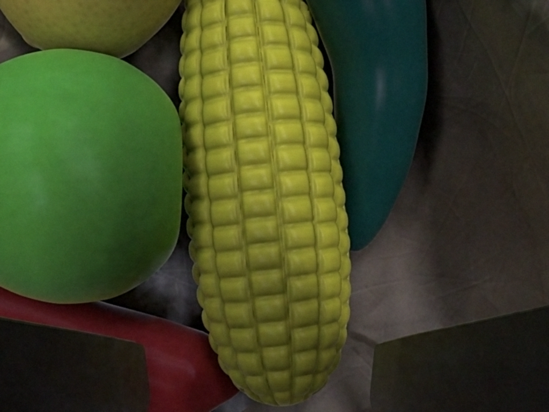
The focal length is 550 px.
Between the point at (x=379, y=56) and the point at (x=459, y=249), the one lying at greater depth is the point at (x=459, y=249).
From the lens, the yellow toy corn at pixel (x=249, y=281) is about 9.2 cm away.
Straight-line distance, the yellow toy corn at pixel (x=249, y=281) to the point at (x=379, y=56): 4.6 cm.
